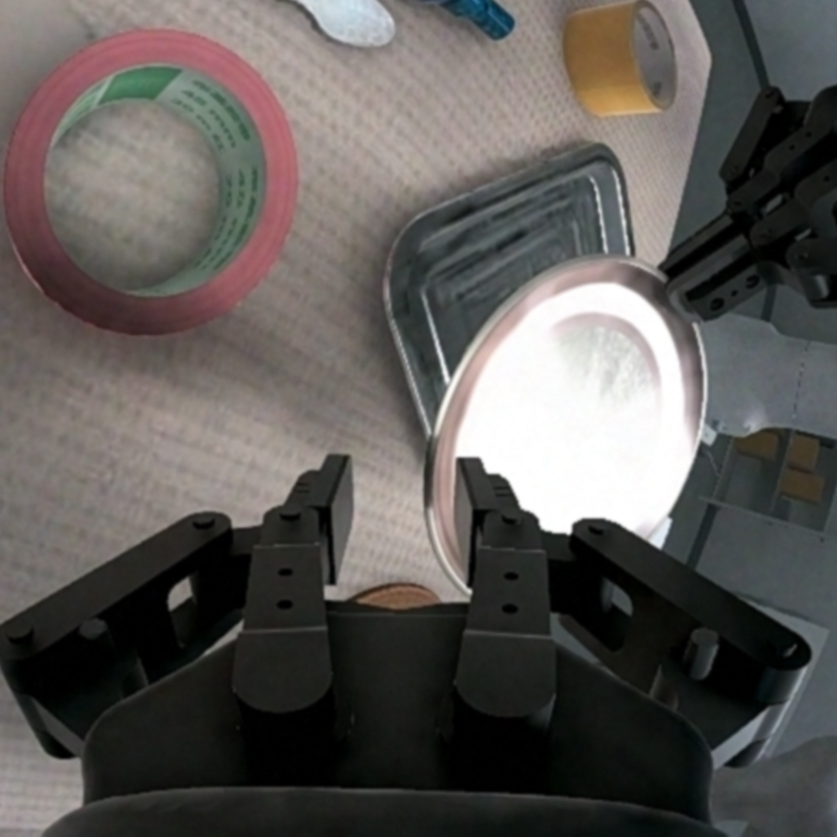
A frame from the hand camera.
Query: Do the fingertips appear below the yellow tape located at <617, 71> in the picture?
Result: Yes.
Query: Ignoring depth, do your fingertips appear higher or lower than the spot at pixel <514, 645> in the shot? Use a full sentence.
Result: The fingertips are higher in the shot.
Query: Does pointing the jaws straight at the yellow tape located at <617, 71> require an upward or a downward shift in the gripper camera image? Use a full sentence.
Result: In the camera picture, the jaws need to travel toward the yellow tape located at <617, 71> by going up.
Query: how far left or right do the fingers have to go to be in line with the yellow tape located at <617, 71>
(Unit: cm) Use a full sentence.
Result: The sideways correction needed to align the end effector with the yellow tape located at <617, 71> is 14.7 centimetres right.
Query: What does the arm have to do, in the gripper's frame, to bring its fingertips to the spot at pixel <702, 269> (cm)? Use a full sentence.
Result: Reaching the spot at pixel <702, 269> means the fingers travel 10.7 centimetres right, 6.6 centimetres up and 3.6 centimetres forward.
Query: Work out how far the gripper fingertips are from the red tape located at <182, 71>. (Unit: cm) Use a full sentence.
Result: From the fingertips, the distance to the red tape located at <182, 71> comes to 15.4 centimetres.
